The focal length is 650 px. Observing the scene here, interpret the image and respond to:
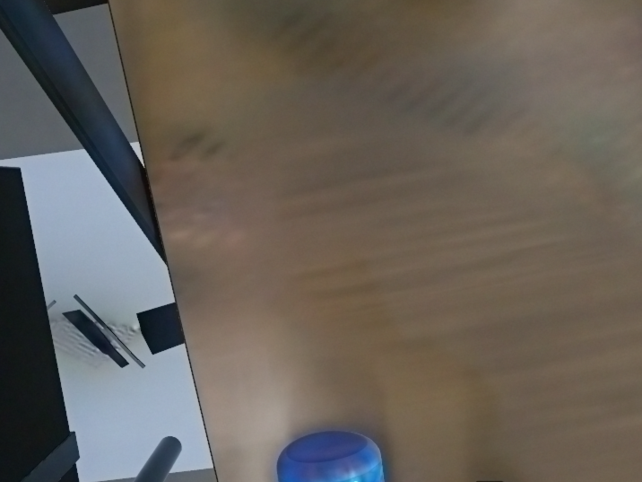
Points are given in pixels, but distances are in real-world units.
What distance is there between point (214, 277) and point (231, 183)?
20mm

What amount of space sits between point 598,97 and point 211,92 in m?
0.080

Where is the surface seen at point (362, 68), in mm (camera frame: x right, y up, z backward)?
(9, 35, -136)

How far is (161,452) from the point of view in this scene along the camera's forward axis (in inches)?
32.76

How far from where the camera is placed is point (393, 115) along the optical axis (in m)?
0.137

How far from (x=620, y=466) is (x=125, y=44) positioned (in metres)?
0.140

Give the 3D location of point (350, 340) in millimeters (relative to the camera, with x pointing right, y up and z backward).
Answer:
(6, -22, -141)

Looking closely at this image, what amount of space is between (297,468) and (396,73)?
82mm

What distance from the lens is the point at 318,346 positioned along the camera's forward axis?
0.141 meters

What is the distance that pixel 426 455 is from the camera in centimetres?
14.3

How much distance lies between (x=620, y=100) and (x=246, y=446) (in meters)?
0.108

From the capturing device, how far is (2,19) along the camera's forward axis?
92mm

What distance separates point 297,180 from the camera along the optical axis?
13.8 cm

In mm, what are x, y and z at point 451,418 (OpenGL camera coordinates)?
(29, -39, -142)

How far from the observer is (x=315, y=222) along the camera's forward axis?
139 mm

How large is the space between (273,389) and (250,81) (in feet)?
0.216

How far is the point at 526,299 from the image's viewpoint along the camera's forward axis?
0.139 metres

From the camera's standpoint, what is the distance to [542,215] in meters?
0.138
